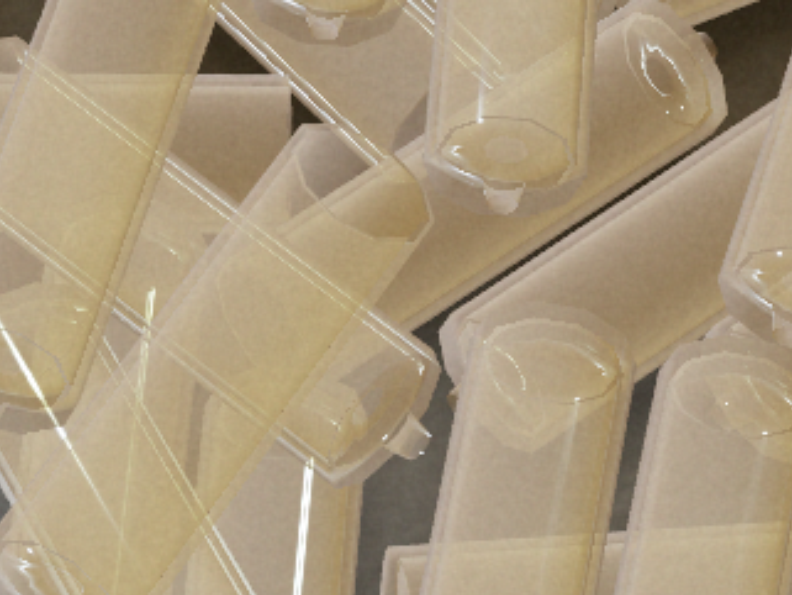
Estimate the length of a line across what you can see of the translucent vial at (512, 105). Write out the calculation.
Actual span: about 1.5 cm
Endpoints: (427, 100), (591, 111)
Apparent span = sqrt((591 - 427)^2 + (111 - 100)^2) = 164 px
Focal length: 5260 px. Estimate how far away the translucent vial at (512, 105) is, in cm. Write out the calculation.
Depth = focal length * actual span / apparent span = 5260 * 1.5 / 164 = 48.1 cm
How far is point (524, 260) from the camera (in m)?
0.484
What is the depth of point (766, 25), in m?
0.501
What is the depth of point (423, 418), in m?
0.473
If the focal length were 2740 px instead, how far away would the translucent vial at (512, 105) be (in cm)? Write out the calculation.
Depth = focal length * actual span / apparent span = 2740 * 1.5 / 164 = 25.1 cm
